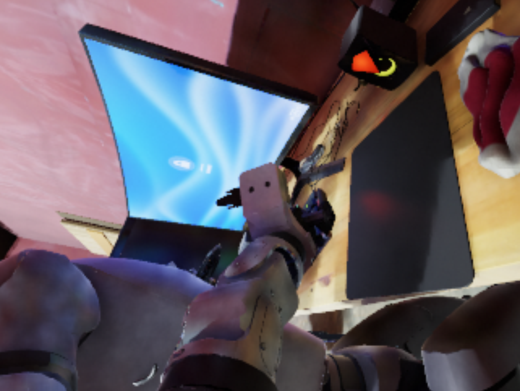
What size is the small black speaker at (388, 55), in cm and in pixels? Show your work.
True size: about 11.8 cm
Edges: (345, 34), (416, 68)
Apparent size = sqrt((416 - 345)^2 + (68 - 34)^2) = 79 px
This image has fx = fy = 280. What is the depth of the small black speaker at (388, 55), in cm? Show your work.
Distance = focal length * true size / apparent size = 280 * 11.8 / 79 = 41.8 cm
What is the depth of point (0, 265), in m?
0.168
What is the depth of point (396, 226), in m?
0.337
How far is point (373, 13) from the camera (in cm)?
39.3
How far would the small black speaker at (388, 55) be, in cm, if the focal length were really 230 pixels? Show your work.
Distance = focal length * true size / apparent size = 230 * 11.8 / 79 = 34.4 cm
